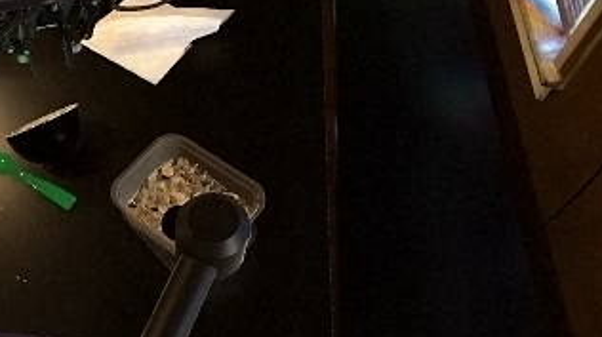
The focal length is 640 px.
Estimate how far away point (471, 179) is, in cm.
134.2
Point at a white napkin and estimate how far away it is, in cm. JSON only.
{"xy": [159, 29], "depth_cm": 111.6}
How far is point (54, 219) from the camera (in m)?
0.897
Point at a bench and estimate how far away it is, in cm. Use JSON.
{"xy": [446, 235], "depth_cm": 125.8}
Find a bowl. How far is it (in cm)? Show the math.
Location: (44, 145)
Edges: (18, 155), (83, 123)
Apparent size = √((83 - 18)² + (155 - 123)²) = 72 px
Actual size ≈ 9.9 cm
Depth = focal length · actual size / apparent size = 640 · 9.9 / 72 = 88.0 cm
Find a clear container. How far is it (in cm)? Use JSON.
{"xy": [220, 174], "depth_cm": 88.9}
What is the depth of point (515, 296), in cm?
118.8
